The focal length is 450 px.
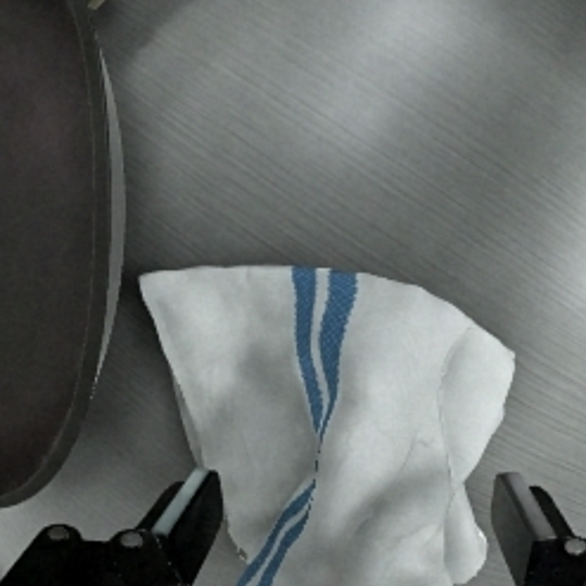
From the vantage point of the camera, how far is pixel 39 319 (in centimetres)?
21.4

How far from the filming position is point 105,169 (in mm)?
136

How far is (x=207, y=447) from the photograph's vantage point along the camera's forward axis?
0.606 feet

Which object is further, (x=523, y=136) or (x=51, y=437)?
(x=51, y=437)

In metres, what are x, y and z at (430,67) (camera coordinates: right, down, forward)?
(0.059, -0.097, 0.169)

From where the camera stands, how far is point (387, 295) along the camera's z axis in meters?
0.137

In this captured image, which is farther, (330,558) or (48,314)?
(48,314)

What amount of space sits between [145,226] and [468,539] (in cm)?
20.1

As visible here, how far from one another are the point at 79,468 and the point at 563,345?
0.869 ft

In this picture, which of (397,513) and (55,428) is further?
(55,428)

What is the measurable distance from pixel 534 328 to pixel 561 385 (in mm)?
35

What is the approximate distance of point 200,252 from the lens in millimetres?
198

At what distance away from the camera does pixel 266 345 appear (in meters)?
0.176

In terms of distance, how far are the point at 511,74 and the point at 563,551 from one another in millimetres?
185

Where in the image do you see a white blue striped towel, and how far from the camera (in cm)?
(333, 451), 12.4 cm

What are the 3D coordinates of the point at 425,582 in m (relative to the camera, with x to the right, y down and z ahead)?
(0.041, 0.109, 0.137)

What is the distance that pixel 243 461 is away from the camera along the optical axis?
18.2 centimetres

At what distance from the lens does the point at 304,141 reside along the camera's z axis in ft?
0.600
